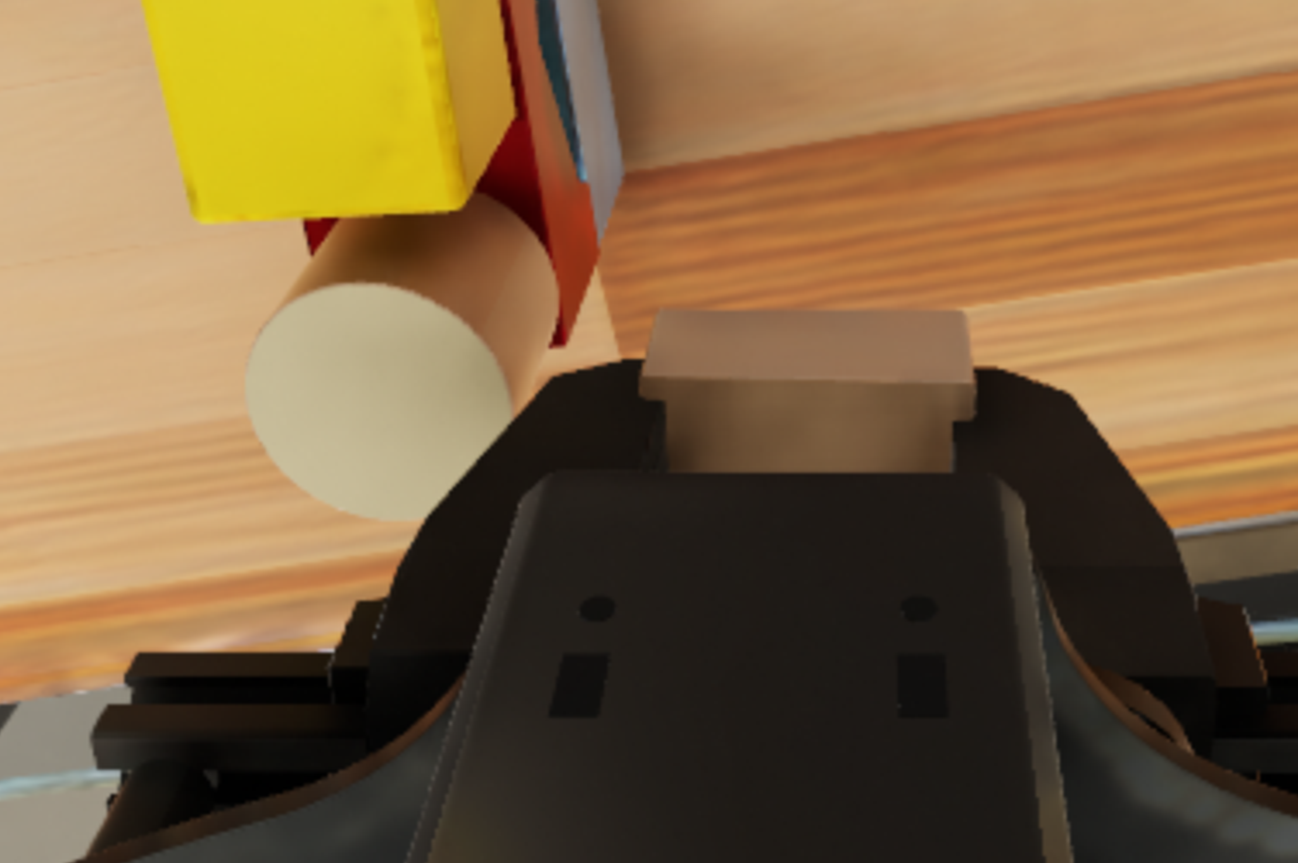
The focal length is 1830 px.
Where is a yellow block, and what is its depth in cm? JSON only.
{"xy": [295, 115], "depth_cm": 18.3}
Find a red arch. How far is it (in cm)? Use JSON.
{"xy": [533, 174], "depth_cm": 21.7}
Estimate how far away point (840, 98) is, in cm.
27.5
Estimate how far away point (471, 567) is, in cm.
13.4
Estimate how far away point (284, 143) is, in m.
0.185
